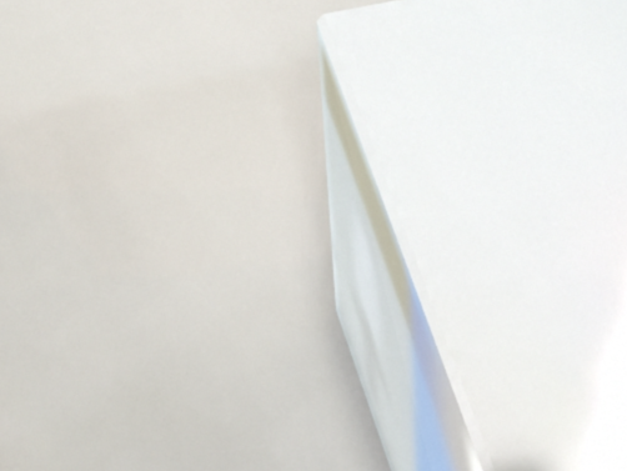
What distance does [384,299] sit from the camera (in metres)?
0.263

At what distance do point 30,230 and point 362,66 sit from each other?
0.277 ft

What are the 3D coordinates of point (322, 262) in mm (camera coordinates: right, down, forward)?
(1, 4, 318)

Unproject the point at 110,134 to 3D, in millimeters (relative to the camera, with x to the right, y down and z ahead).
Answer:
(-32, -16, 336)

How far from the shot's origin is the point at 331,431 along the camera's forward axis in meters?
0.298

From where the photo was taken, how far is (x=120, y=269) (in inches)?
12.54

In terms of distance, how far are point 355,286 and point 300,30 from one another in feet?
0.251

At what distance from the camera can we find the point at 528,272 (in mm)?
237

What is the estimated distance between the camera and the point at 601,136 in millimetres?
249

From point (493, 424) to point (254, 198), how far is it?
0.359 ft

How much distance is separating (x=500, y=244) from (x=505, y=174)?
0.011 m

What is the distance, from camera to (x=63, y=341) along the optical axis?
12.22 inches

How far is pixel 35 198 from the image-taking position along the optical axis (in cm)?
32.8

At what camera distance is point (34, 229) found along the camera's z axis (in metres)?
0.324

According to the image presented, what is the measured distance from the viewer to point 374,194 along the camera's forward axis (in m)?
0.251

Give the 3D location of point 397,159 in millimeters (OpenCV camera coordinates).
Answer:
(10, -9, 248)

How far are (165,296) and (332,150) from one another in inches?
1.95

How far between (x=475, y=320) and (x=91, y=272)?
10.0 cm
